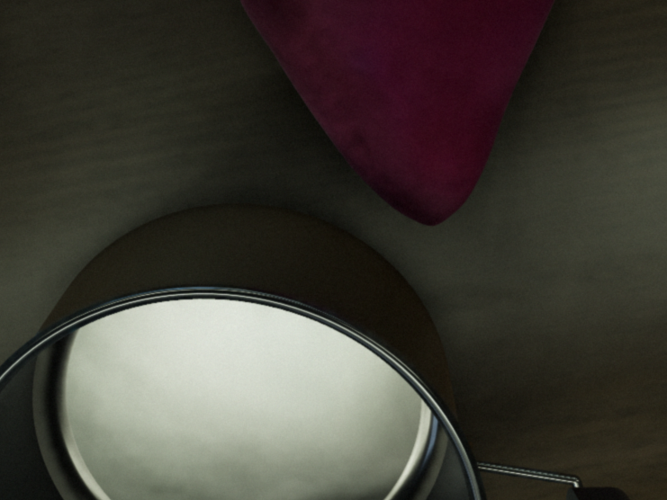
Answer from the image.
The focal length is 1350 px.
How far away does pixel (390, 298) sit from the point where this was shot?
260 millimeters
How far away does pixel (423, 379) sit from the point where this was shot?
223 millimeters
How far away does pixel (22, 31) sit from the point where this was shot?
273 millimeters
How far away does pixel (548, 264) sit from the point where this was shot?
285 millimeters
How far away does pixel (656, 336) sit from the point where this was shot?
289 millimeters
How far away does pixel (644, 340) sit from the point where this was shot?
290 millimeters
How far away from the viewer does pixel (292, 355) sit?
291 millimeters
What's the spatial distance between pixel (548, 264) and pixel (644, 340)?
27 millimeters
